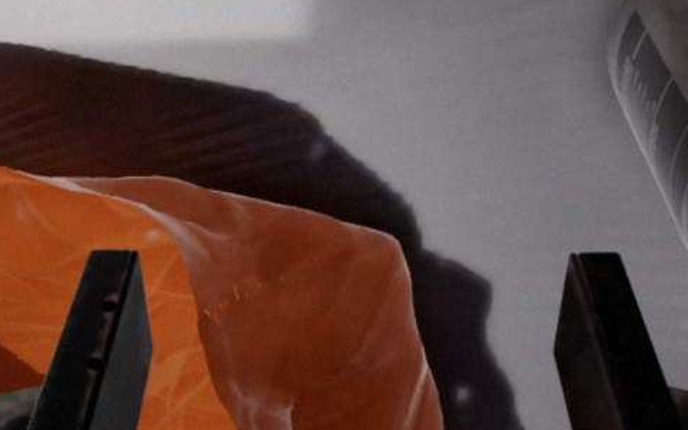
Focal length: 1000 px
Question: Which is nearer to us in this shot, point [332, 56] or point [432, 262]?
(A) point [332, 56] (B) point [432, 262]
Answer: (A) point [332, 56]

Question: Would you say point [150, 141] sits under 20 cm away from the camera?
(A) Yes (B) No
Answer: (B) No

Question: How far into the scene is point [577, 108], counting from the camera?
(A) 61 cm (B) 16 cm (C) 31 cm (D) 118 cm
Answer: (C) 31 cm

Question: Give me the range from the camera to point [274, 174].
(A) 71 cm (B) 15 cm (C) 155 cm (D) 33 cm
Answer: (D) 33 cm

